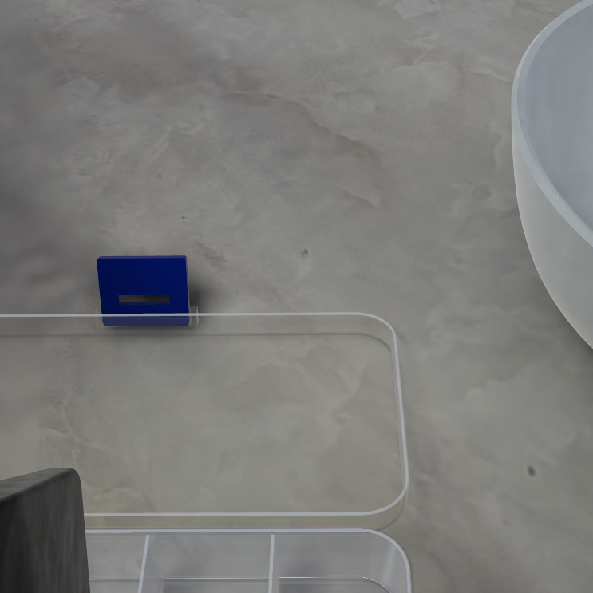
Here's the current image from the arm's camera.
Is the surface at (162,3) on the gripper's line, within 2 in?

No.

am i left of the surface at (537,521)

Yes.

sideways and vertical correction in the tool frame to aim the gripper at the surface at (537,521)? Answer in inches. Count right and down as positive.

1.7, 2.5

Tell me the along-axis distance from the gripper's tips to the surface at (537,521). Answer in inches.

4.3

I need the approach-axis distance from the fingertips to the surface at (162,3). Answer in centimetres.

30.5

